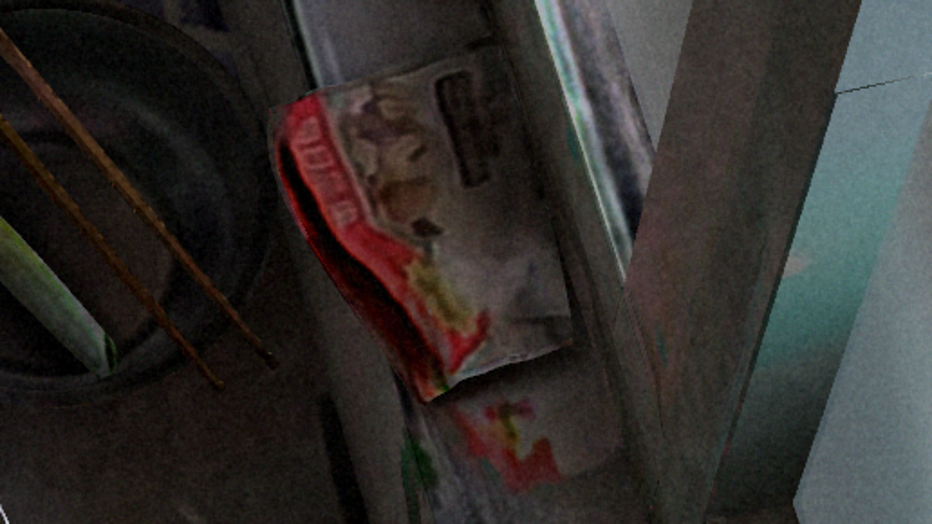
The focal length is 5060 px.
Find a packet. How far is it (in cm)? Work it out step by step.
Position in the image: (414, 235)
Edge pixels: (321, 264), (543, 190)
Size in pixels = sqrt((543 - 321)**2 + (264 - 190)**2) = 234 px
Physical size ~ 9.9 cm
Depth = focal length * physical size / size in pixels = 5060 * 9.9 / 234 = 214.1 cm
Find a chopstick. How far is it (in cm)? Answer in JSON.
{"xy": [42, 89], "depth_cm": 225.6}
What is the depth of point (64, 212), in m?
2.235
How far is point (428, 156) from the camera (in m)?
2.152
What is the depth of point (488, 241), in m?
2.132
